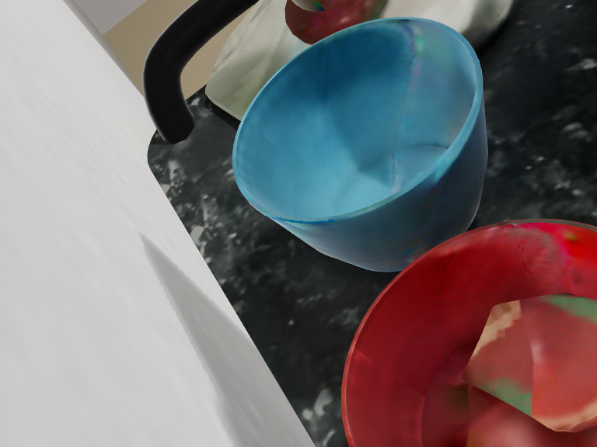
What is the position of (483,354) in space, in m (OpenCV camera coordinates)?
(0.062, 0.044, 0.269)

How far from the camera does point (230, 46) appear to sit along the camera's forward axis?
19.27 inches

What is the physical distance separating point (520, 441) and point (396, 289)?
0.07 meters

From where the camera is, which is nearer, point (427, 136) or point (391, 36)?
point (391, 36)

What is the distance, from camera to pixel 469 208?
12.53 inches

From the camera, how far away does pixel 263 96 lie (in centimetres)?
35.5

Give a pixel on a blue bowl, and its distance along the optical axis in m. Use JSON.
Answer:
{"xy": [321, 168], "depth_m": 0.376}

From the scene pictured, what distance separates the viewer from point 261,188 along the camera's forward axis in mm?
340

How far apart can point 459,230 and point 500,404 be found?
7.5cm

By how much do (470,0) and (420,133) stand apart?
0.08 metres

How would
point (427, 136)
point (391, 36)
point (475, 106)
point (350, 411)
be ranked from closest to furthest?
1. point (350, 411)
2. point (475, 106)
3. point (391, 36)
4. point (427, 136)

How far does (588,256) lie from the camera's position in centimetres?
27.4

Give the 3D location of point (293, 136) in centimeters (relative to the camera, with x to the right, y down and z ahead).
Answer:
(-0.2, -3.9, 36.6)

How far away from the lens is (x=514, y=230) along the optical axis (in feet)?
0.93

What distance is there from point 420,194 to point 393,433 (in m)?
0.08

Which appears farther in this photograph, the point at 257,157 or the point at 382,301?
the point at 257,157

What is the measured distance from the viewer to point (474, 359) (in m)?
0.27

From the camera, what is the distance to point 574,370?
24.5cm
